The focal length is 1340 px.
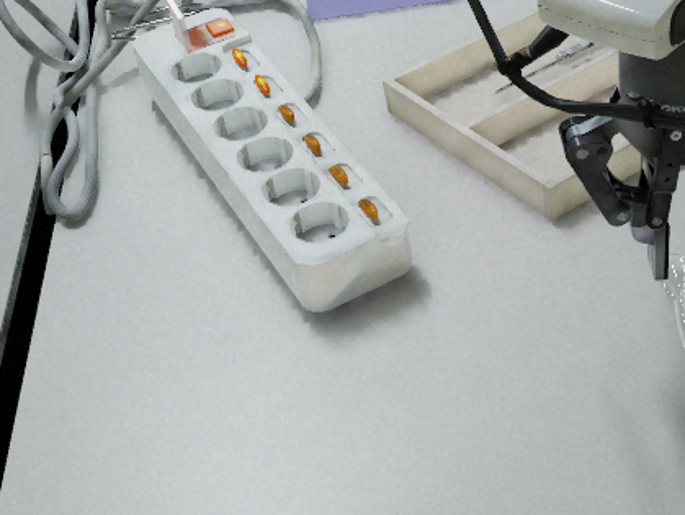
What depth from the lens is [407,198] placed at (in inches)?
35.41

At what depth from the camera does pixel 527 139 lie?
36.70 inches

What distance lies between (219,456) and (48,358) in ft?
0.473

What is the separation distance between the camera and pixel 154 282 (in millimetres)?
865

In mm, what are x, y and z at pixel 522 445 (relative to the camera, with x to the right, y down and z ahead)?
(97, 101, 713)

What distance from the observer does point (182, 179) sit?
95.1 centimetres

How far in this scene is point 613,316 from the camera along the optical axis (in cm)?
78.2

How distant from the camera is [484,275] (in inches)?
32.54

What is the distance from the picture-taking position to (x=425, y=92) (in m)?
0.989

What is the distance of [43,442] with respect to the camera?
0.767 m

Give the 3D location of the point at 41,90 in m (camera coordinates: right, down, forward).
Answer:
(-0.232, -0.130, 1.069)

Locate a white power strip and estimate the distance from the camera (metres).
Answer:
(208, 95), 0.961 metres

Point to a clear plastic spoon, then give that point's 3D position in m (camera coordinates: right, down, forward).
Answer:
(679, 270), at (0.205, 0.008, 0.800)
